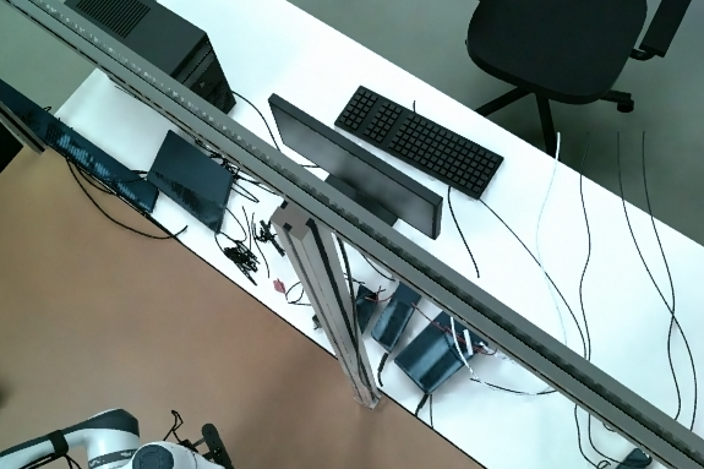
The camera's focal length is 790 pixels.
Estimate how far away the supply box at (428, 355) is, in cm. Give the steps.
True span ≈ 12.2 cm
Edge pixels: (412, 339), (450, 377)
Span in pixels = √((450 − 412)² + (377 − 339)²) = 54 px
Distance = focal length × true span ÷ span in pixels = 790 × 12.2 ÷ 54 = 178.5 cm
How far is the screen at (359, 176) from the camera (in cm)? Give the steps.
True span ≈ 47.5 cm
Edge pixels: (275, 124), (440, 226)
Span in pixels = √((440 − 275)² + (226 − 124)²) = 194 px
Distance = focal length × true span ÷ span in pixels = 790 × 47.5 ÷ 194 = 193.4 cm
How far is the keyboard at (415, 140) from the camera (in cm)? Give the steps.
True span ≈ 43.2 cm
Edge pixels: (346, 105), (491, 179)
Span in pixels = √((491 − 346)² + (179 − 105)²) = 163 px
Distance = focal length × true span ÷ span in pixels = 790 × 43.2 ÷ 163 = 209.4 cm
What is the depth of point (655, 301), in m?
1.86
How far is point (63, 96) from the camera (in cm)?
309.8
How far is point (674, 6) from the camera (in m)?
2.13
